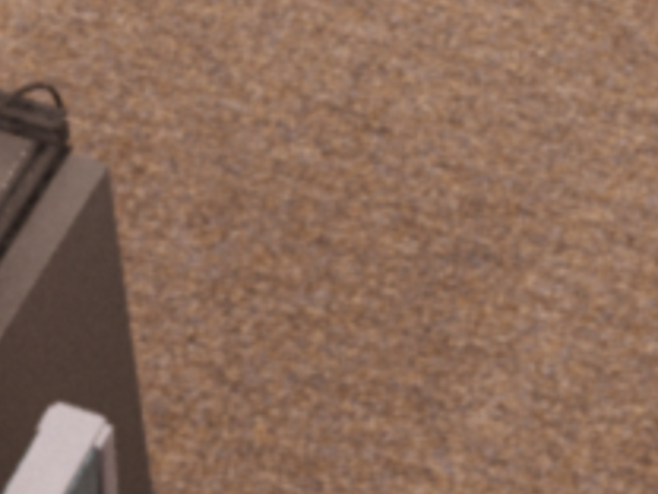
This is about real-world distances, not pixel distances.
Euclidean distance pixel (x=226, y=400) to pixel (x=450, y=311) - 0.19 metres
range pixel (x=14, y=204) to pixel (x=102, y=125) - 0.74 metres
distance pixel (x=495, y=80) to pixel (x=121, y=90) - 0.29 metres
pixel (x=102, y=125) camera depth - 4.36 metres
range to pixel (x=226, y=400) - 4.16 metres
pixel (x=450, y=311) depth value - 4.21 metres
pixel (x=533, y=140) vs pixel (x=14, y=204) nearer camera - Pixel (x=14, y=204)
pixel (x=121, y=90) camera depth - 4.38 metres
